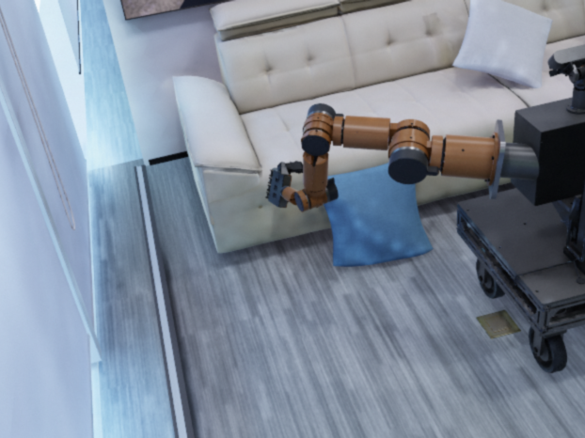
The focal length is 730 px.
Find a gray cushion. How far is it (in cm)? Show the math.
Pixel: (506, 55)
Opposite edges: (465, 30), (544, 51)
Size in pixels = √((544 - 465)² + (51 - 30)²) = 82 px
Physical size ≈ 38.0 cm
Distance from the camera = focal length × physical size / size in pixels = 730 × 38.0 / 82 = 338.3 cm
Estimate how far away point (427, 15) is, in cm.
359.3
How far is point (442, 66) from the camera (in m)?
3.647
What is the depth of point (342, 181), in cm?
304.0
